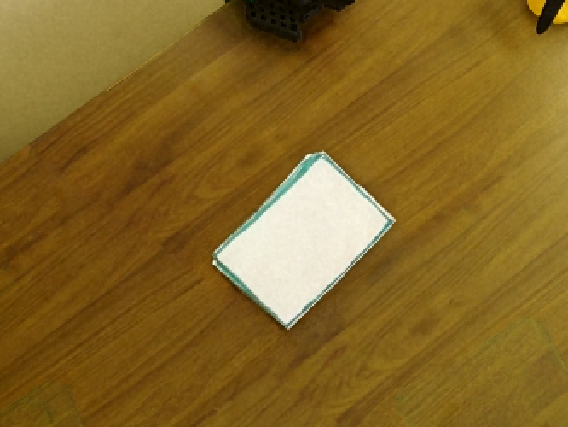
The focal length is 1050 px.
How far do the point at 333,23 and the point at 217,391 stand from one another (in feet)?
1.274

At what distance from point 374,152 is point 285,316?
185mm

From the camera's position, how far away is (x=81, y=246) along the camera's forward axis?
1.005m

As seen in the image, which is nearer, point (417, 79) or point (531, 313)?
point (531, 313)

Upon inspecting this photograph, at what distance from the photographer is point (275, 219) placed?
100.7cm

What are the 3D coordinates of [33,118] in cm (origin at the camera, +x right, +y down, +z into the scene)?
(-48.9, -18.4, 206.4)

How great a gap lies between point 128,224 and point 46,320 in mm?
117

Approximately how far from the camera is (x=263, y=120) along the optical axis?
1.039 m

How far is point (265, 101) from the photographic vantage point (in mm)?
1045

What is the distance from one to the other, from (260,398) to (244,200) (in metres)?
0.191

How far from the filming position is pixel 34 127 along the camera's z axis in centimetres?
209.8

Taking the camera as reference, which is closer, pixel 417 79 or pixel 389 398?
pixel 389 398

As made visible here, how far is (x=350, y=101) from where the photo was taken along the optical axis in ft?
3.423

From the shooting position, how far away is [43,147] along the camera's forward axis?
3.393 ft

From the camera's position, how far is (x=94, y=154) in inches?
40.60

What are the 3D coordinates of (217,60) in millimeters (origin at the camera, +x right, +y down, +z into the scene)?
(-67, -153, 1058)
